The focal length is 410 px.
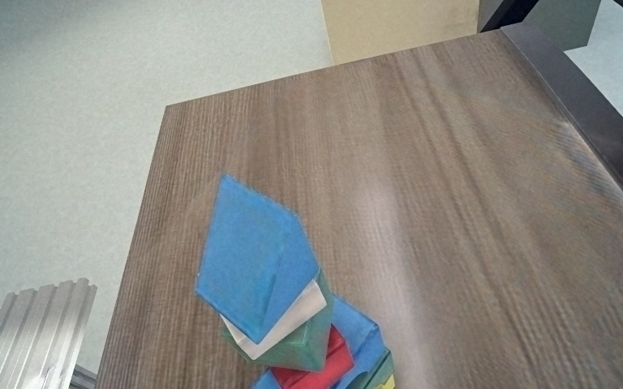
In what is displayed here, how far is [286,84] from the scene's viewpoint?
490 millimetres

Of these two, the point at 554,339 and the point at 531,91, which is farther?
the point at 531,91

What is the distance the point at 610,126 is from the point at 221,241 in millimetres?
356

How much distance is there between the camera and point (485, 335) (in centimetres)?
26.2

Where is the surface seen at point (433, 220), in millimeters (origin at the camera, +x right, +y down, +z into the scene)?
(96, 20, 325)

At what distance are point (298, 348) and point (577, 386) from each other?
19.5 cm

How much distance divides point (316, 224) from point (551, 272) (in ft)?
0.570

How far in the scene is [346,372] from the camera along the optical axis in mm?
175

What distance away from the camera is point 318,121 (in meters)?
0.434

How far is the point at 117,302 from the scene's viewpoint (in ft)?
1.115

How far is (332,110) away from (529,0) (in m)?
0.247

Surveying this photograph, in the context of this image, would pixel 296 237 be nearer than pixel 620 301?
Yes

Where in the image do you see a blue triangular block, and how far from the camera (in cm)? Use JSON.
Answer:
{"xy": [249, 251], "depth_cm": 11.4}

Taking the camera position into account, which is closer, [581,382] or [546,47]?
[581,382]

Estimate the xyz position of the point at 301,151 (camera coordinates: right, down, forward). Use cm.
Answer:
(-1.0, -4.2, 40.9)

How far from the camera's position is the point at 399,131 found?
0.397 metres

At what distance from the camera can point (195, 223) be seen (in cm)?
37.8

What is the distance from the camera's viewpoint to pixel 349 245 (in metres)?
0.327
